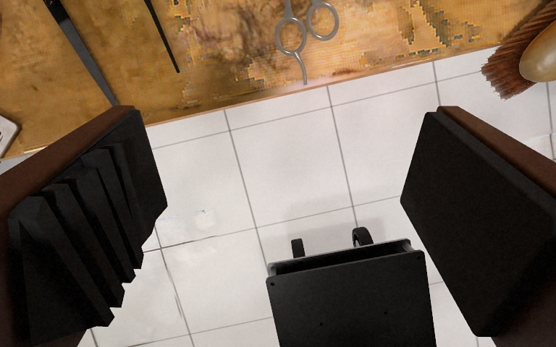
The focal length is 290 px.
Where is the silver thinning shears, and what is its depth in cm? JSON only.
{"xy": [287, 14], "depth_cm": 19.5}
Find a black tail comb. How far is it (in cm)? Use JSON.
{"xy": [166, 45], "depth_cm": 20.0}
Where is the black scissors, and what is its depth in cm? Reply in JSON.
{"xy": [98, 76], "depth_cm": 20.4}
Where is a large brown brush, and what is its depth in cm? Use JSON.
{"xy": [533, 45], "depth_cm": 17.3}
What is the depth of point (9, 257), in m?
0.03
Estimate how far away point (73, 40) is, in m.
0.20
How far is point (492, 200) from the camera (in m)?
0.04
